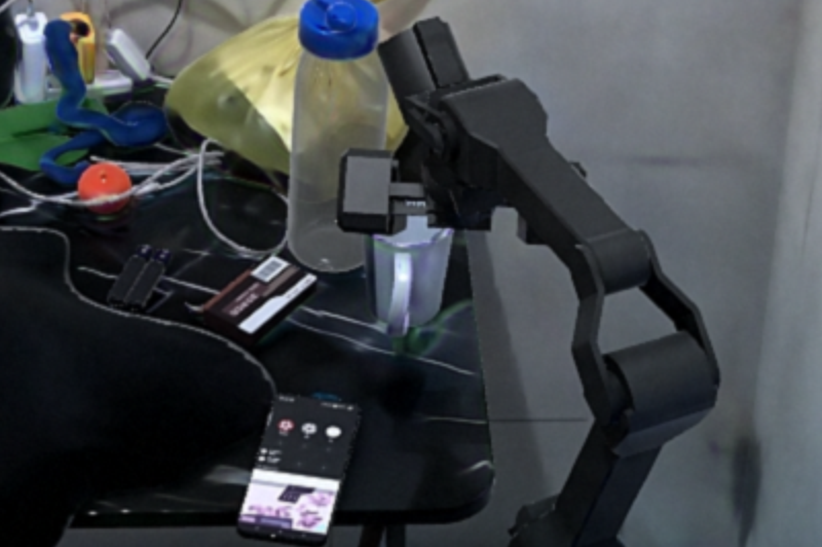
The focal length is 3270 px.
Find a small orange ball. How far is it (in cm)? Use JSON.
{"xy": [99, 181], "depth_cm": 286.5}
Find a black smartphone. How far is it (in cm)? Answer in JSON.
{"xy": [309, 453], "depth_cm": 263.8}
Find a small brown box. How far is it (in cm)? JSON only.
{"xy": [278, 288], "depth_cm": 279.2}
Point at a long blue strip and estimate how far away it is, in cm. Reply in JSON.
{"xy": [144, 128], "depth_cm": 296.2}
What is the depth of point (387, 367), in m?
2.739
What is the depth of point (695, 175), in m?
3.165
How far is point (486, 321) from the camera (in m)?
3.269
